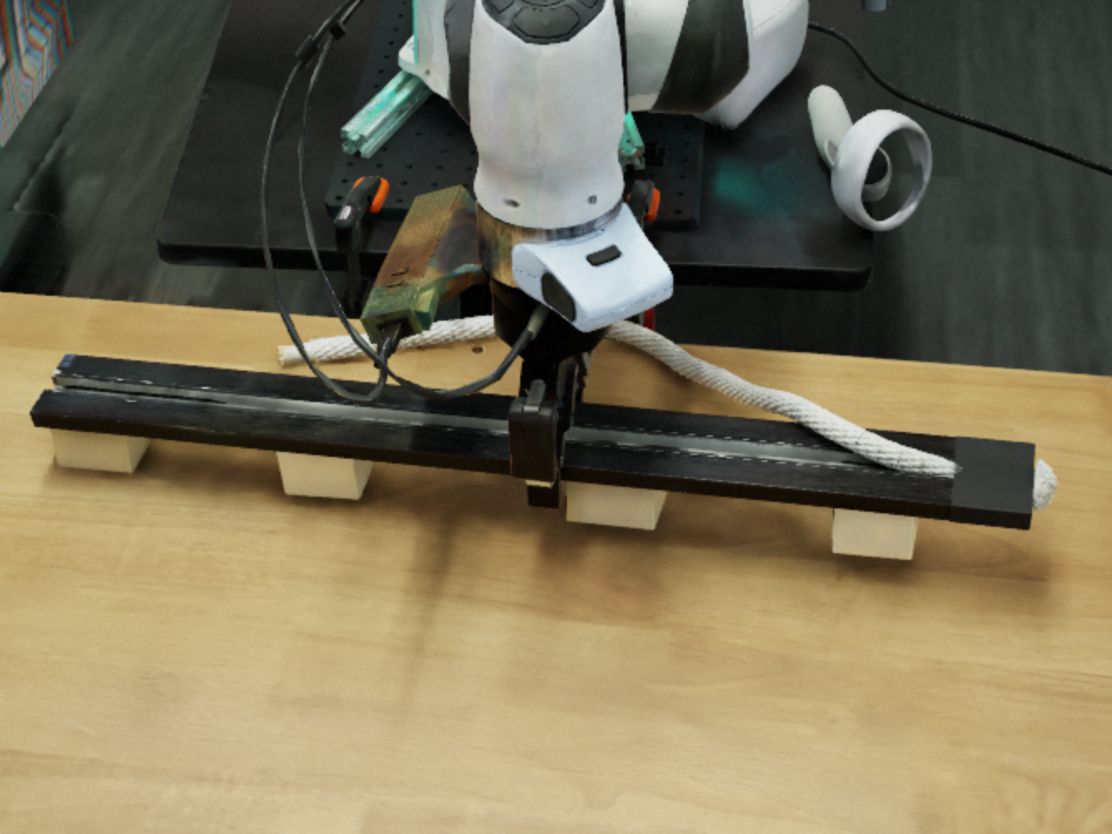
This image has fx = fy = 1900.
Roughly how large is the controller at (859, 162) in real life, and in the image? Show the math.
True size ≈ 10.3 cm
Edge pixels: (816, 146), (927, 187)
Size in pixels = sqrt((927 - 816)^2 + (187 - 146)^2) = 118 px
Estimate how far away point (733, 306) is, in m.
2.666
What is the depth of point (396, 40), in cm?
176.7
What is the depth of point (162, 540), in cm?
129.8
